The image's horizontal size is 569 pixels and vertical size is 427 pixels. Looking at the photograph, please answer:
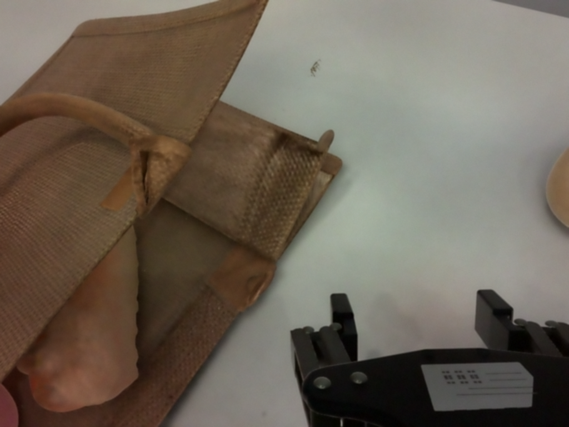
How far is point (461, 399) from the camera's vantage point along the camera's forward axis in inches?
4.56

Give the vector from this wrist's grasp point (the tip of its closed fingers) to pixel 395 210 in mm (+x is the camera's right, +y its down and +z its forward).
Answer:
(18, -43, 101)

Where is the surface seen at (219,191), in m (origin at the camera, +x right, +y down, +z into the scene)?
(-0.042, -0.014, 0.300)

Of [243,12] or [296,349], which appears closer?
[296,349]

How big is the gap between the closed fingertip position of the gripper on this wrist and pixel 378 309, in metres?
0.07

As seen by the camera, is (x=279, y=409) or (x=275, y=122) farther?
(x=275, y=122)

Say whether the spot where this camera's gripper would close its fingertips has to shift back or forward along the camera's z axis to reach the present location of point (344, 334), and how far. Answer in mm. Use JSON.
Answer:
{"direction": "back", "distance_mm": 30}

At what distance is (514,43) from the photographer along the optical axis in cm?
34.7

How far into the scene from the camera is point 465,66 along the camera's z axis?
343 millimetres

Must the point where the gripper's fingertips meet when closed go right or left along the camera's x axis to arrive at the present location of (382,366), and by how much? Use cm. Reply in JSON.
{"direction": "left", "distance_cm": 2.5}

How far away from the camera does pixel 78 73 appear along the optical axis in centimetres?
31.7

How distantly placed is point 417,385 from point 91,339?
15.8cm

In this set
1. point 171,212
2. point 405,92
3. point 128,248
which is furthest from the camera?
point 405,92

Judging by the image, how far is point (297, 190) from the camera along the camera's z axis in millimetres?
275

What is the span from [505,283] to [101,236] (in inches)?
8.39

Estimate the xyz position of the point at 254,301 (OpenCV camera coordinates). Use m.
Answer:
(-0.018, 0.051, 0.271)

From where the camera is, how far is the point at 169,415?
0.25 meters

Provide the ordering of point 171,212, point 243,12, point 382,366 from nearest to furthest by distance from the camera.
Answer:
1. point 382,366
2. point 243,12
3. point 171,212

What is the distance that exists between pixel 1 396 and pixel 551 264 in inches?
11.89

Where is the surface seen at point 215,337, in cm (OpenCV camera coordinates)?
(-3.9, 7.0, 26.3)

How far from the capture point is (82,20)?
443mm

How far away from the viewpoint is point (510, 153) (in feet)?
0.99

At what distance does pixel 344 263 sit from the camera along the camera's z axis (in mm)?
280

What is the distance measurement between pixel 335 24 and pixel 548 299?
265 millimetres

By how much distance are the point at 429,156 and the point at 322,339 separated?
0.19 m

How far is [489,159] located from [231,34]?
0.614ft

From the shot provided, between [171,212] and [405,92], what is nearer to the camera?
[171,212]
